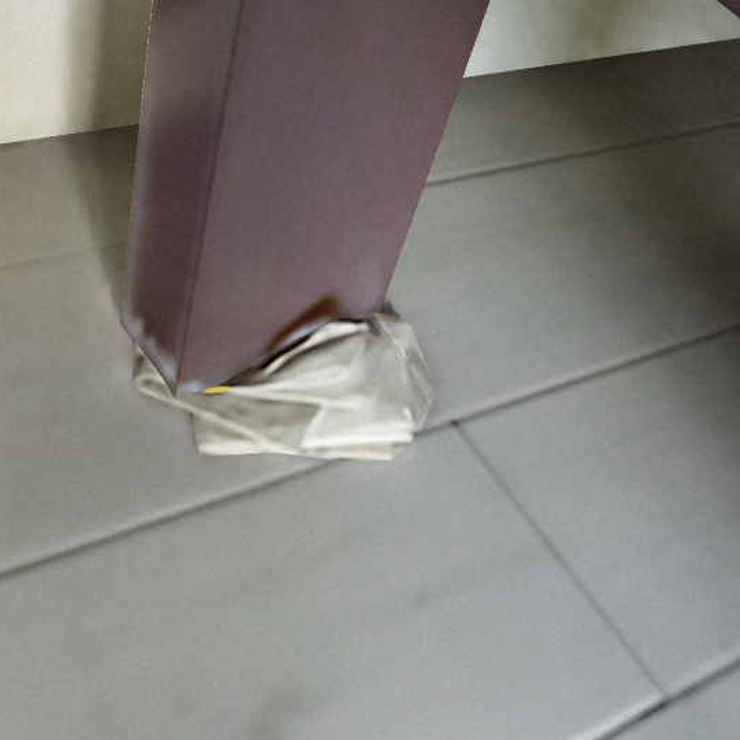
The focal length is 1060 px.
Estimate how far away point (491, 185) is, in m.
0.622
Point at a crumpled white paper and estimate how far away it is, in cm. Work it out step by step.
Position in the image: (269, 406)
Endpoints: (179, 407), (432, 381)
Size in the image = √((432 − 179)² + (407 − 381)²) = 254 px
Real size ≈ 12.0 cm
Depth = focal length × real size ÷ size in the image = 1060 × 12.0 ÷ 254 = 50.1 cm
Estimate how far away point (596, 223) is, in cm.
62.3
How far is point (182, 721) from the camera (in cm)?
37.4
